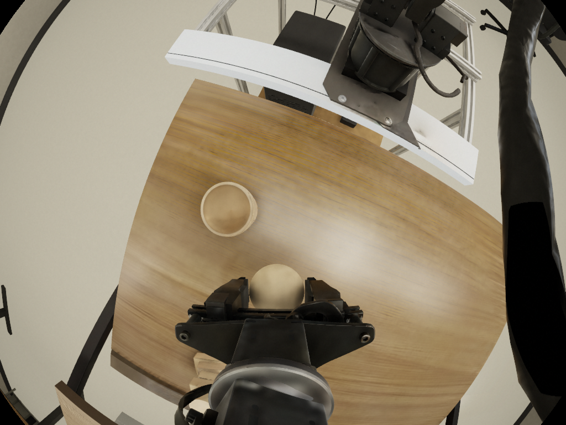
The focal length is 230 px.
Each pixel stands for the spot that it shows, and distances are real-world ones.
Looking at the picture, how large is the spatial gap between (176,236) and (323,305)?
200 mm

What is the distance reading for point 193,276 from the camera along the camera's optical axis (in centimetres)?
24.6

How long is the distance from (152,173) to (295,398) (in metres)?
0.272

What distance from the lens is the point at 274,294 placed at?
145 mm

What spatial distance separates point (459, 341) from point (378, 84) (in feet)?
1.283

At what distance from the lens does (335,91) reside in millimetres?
253

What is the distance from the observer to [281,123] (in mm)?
246

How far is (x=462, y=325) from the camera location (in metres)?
0.246

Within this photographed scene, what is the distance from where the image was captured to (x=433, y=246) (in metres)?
0.246

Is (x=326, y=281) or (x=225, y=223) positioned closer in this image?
(x=225, y=223)

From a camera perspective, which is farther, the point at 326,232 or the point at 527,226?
the point at 326,232

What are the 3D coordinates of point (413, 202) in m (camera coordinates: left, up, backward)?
(-0.157, 0.012, -0.246)

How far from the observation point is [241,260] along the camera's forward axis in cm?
24.6

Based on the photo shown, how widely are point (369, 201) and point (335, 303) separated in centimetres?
16.1

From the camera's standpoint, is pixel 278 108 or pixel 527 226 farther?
pixel 278 108

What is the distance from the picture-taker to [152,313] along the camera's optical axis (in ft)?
0.805

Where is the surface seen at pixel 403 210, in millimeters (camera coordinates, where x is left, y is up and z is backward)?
(-142, 2, -246)
